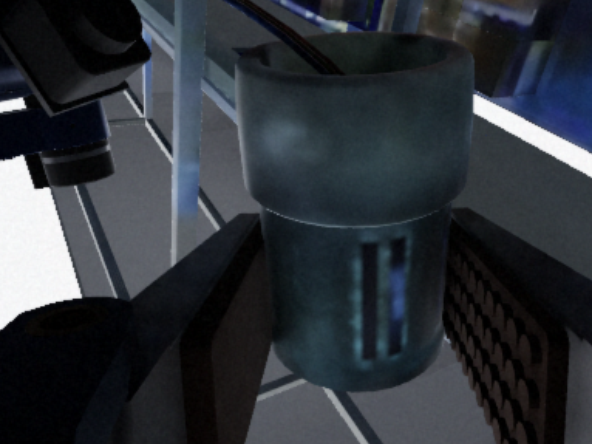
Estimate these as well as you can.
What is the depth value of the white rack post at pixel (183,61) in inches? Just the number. 33.2
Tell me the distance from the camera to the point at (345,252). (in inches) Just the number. 2.9
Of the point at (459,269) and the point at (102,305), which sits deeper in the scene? point at (459,269)
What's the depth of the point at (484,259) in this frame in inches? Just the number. 2.7
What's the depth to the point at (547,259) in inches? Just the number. 2.6
